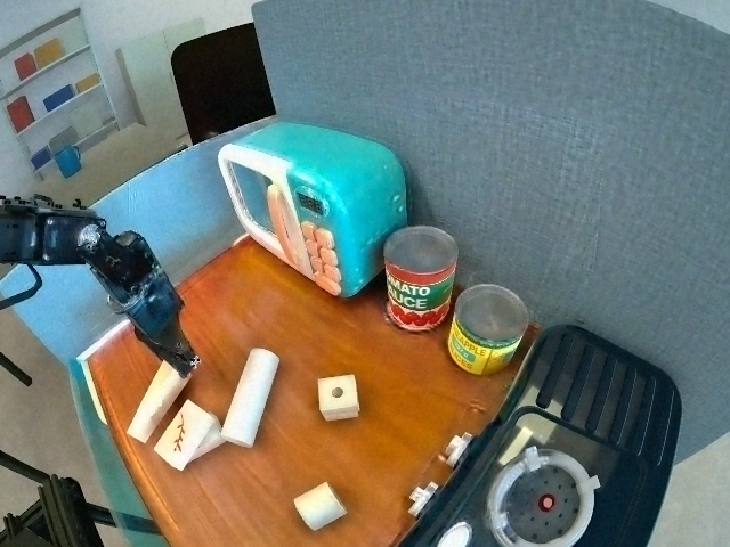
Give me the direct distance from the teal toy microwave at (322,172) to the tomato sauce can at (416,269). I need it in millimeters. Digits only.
119
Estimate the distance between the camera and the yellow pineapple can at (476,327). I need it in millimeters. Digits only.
272
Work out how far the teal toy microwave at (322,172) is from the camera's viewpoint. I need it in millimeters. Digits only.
272
